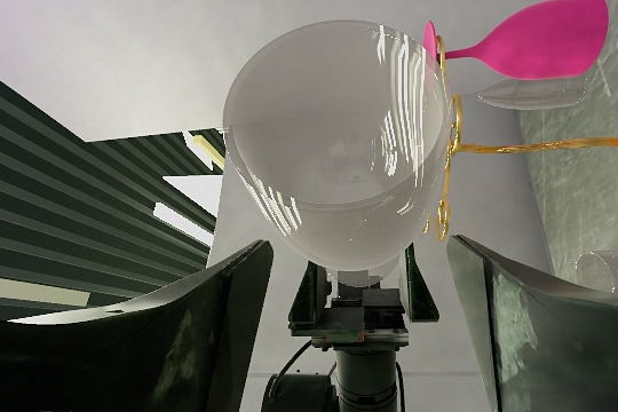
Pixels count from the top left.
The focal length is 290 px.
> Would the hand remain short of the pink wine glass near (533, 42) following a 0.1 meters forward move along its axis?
yes
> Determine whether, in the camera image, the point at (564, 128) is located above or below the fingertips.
In the camera image, the point at (564, 128) is above the fingertips.
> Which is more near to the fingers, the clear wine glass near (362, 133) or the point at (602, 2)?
It would be the clear wine glass near (362, 133).
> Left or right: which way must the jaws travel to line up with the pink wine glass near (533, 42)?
The pink wine glass near (533, 42)? right.
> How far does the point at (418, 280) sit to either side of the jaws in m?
Maybe 0.050 meters right.
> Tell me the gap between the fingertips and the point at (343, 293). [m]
I'd put it at 0.237 meters.
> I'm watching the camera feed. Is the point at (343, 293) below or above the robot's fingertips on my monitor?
In the picture, the point at (343, 293) is below the robot's fingertips.
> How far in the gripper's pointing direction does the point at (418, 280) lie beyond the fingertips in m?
Looks like 0.020 meters.
